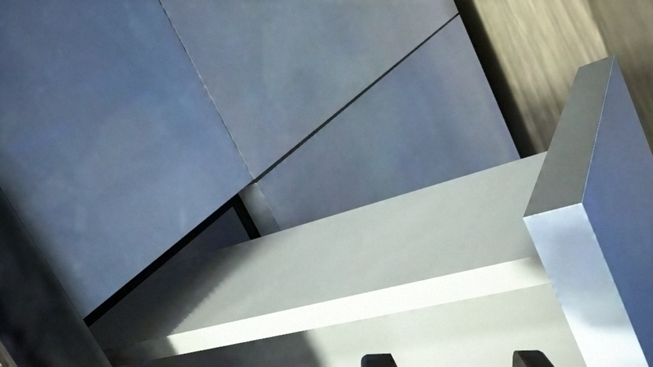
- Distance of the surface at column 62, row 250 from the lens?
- approx. 12.8 inches
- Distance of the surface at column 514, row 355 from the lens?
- approx. 6.3 inches
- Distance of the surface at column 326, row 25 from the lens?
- approx. 23.8 inches
